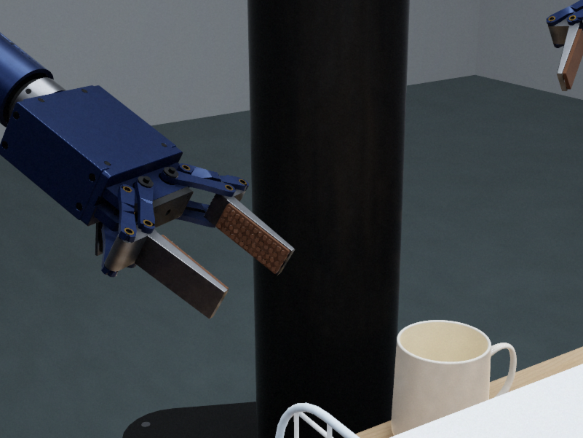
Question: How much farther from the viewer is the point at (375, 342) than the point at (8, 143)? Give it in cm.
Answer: 39.0 cm

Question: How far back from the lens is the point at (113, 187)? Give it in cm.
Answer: 58.0 cm

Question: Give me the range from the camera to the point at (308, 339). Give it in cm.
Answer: 97.4 cm

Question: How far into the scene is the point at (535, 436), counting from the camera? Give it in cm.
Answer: 45.8 cm

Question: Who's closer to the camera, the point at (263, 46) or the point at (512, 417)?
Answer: the point at (512, 417)

